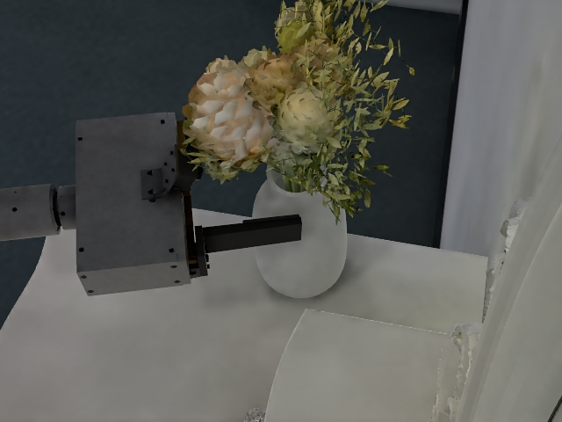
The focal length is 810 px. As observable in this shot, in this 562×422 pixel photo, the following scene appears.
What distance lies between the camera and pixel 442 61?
1.895 metres

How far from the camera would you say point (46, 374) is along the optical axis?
30.65 inches

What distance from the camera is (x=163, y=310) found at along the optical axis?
805 mm

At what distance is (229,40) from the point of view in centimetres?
195.4

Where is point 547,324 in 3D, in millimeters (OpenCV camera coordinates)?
(100, 43, 303)

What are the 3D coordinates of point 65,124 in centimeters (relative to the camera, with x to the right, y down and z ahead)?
(-48.9, -19.6, 185.2)

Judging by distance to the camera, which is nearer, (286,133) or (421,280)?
(286,133)

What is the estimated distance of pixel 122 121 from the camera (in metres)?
0.682

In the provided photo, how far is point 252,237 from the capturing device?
65.1 centimetres

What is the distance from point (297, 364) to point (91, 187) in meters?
0.221

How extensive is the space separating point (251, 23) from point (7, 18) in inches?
23.87

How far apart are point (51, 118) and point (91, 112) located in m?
0.092

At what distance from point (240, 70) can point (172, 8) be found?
4.832ft

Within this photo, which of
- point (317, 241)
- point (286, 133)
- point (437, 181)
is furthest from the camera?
point (437, 181)

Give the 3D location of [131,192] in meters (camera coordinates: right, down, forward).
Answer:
(-0.119, -0.015, 0.648)

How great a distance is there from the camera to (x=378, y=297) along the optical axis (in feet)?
2.629

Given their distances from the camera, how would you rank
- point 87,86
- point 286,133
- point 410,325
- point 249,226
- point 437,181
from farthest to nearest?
point 87,86 > point 437,181 > point 410,325 > point 249,226 > point 286,133

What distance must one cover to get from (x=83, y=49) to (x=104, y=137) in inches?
53.74

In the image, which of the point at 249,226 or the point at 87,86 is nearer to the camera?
the point at 249,226

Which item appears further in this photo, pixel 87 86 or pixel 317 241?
pixel 87 86

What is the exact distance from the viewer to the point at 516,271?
0.335 meters

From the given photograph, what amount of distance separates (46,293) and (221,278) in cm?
17.7

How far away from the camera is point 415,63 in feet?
6.216
